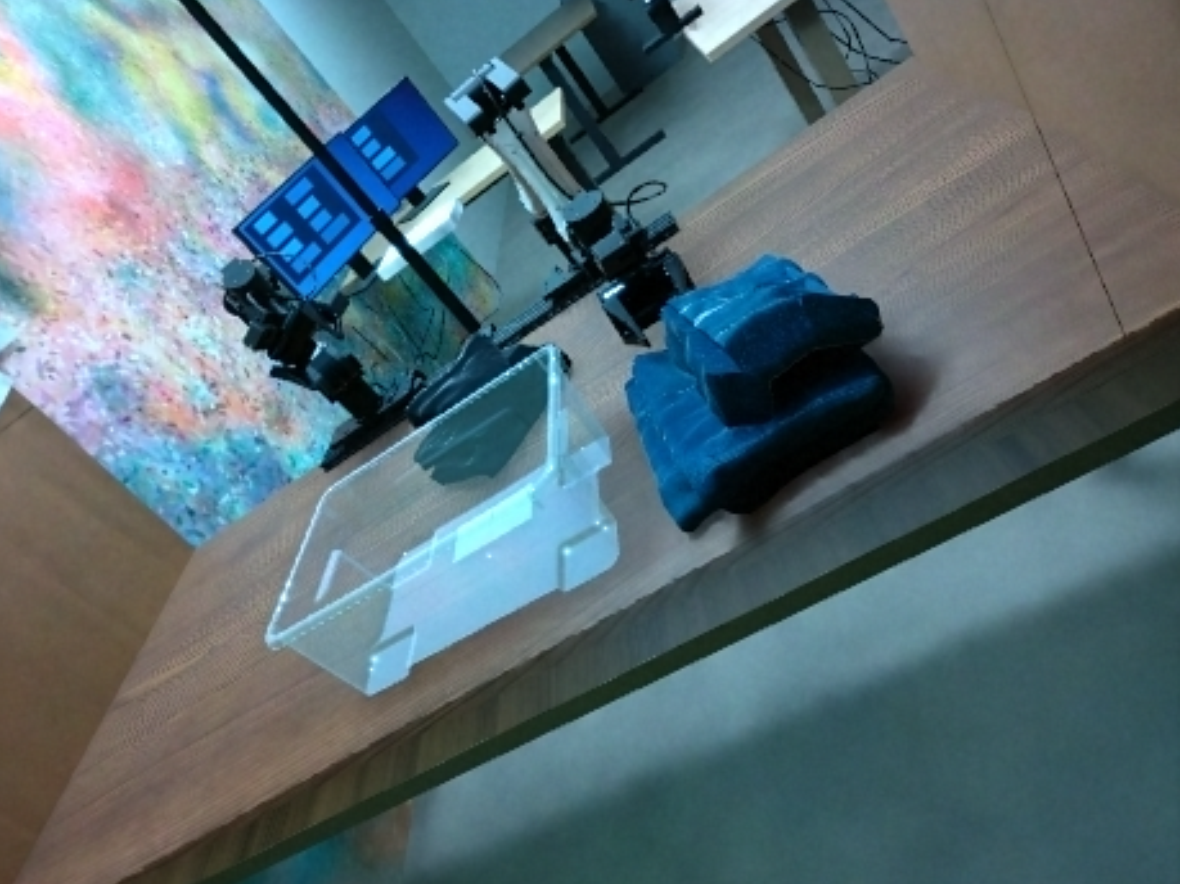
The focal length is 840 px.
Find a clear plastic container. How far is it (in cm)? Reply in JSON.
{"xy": [525, 471], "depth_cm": 106.6}
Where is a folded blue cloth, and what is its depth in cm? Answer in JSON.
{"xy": [754, 325], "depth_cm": 71.6}
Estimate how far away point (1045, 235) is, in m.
0.783
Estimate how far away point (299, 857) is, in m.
1.621
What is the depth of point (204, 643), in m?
1.378
